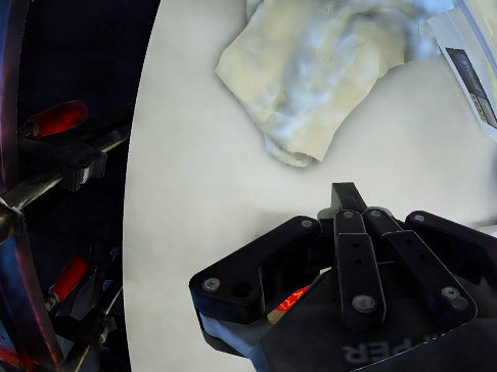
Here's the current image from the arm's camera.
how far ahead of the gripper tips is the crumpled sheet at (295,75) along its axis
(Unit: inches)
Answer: 4.3
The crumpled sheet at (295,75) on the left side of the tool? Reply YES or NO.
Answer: YES.
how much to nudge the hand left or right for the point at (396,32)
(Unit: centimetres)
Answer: right by 6.2
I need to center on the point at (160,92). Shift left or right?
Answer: left
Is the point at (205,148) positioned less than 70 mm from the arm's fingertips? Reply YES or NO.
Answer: NO.
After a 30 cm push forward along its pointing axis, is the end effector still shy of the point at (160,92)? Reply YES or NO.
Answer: NO.
